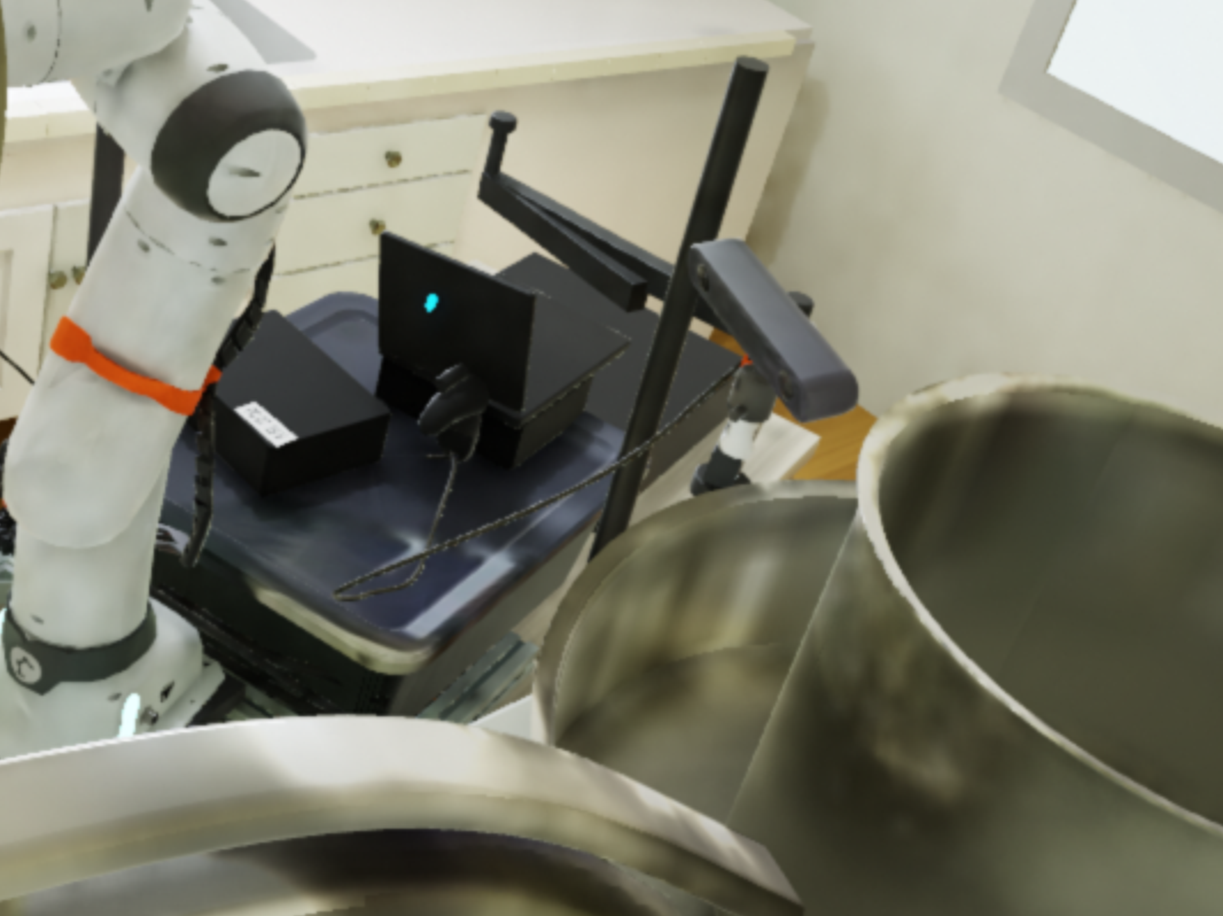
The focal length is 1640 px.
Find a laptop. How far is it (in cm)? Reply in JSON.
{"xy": [457, 308], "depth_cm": 163.1}
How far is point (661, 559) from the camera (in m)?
0.47
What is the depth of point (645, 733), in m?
0.49
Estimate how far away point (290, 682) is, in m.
1.50
